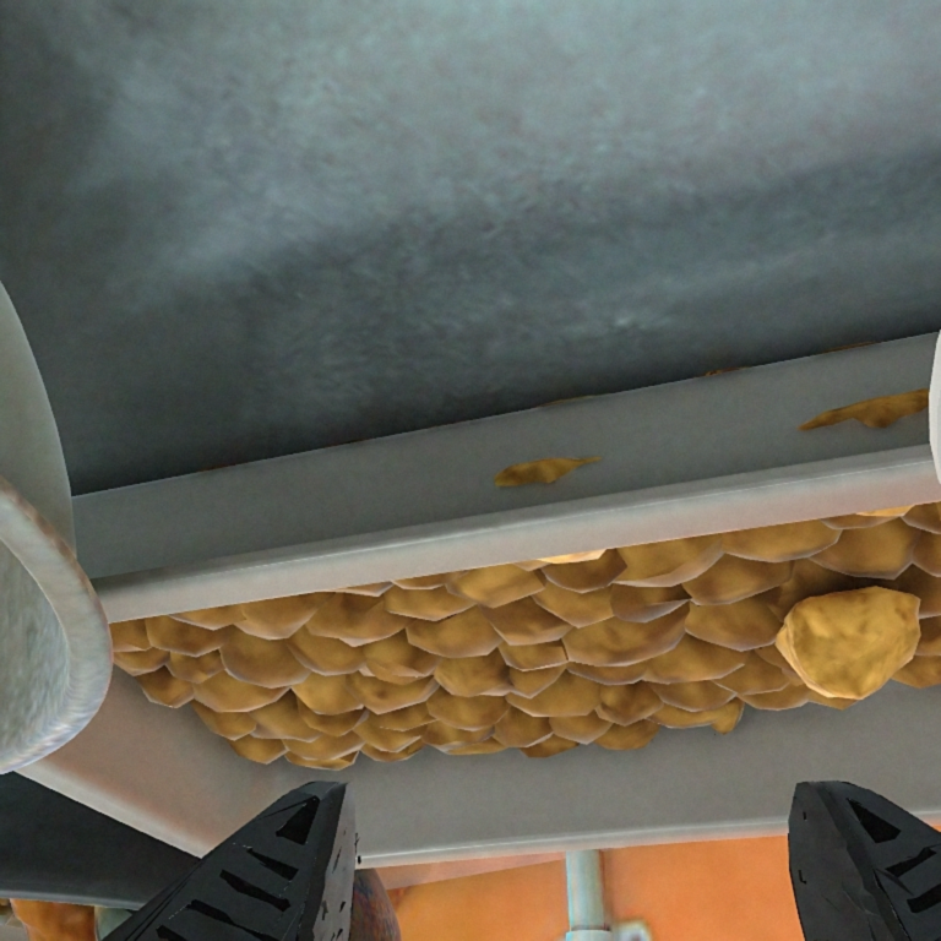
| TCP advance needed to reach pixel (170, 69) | 9.5 cm |
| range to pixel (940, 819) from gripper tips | 25.3 cm |
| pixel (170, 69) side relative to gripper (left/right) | Left |
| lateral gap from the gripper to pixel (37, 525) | Left: 5.5 cm |
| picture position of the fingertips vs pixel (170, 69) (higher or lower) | Lower |
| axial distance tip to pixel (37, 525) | 2.8 cm |
